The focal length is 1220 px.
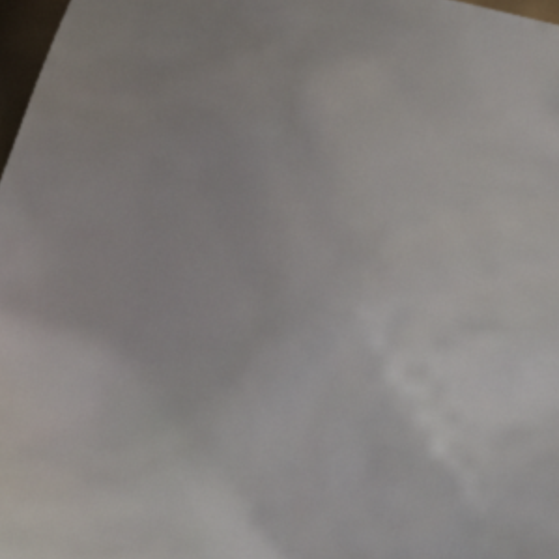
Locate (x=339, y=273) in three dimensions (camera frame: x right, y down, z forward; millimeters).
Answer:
(12, -1, 249)

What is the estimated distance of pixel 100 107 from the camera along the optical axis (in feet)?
0.854

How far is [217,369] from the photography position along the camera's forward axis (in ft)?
0.782

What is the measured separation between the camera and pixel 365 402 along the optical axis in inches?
9.44

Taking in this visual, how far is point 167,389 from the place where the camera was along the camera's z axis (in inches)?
9.29

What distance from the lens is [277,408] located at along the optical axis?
0.236m

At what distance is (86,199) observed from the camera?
252 millimetres

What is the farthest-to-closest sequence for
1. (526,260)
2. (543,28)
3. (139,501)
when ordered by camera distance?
(543,28) → (526,260) → (139,501)

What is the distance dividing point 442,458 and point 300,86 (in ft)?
0.283

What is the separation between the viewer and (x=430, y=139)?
260 mm

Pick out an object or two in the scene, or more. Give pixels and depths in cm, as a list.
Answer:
- white sheet (247,376): 23.8 cm

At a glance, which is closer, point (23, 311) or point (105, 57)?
point (23, 311)

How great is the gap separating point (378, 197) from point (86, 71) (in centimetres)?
6.8

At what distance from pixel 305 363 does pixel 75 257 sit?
0.168 ft

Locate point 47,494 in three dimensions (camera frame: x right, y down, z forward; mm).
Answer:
(-43, 40, 226)

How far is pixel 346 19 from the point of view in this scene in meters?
0.271

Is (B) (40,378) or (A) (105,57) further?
(A) (105,57)

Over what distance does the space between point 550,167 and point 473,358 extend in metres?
0.045
